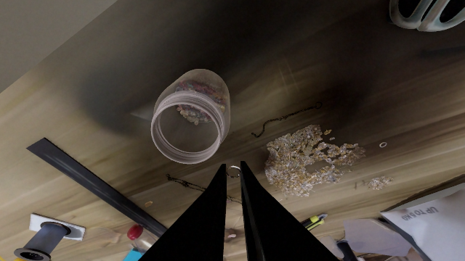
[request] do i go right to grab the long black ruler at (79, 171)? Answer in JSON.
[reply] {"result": false}
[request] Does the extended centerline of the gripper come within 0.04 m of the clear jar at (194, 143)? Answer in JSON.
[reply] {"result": false}
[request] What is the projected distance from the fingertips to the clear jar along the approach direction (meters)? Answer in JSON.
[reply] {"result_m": 0.081}
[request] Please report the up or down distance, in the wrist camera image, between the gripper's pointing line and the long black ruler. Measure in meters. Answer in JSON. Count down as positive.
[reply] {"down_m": 0.147}
